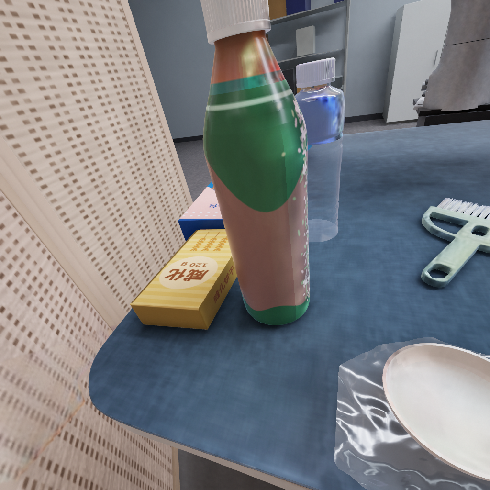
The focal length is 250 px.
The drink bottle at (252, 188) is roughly 2.3 in across.
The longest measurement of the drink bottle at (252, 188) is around 7.4 in.
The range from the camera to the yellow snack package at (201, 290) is 8.6 in.
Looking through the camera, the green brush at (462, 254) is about 9.0 in away.
